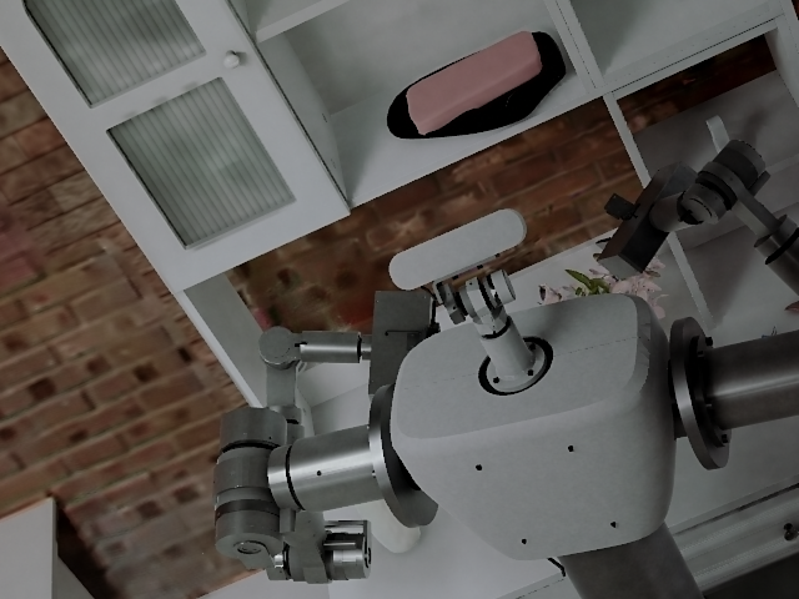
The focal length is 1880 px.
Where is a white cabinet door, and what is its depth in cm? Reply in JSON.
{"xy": [150, 111], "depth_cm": 262.5}
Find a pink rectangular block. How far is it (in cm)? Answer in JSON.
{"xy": [431, 94], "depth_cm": 281.8}
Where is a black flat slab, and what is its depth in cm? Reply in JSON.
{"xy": [537, 90], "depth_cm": 273.4}
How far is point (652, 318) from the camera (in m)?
2.12
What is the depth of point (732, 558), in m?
2.83
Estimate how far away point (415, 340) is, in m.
2.72
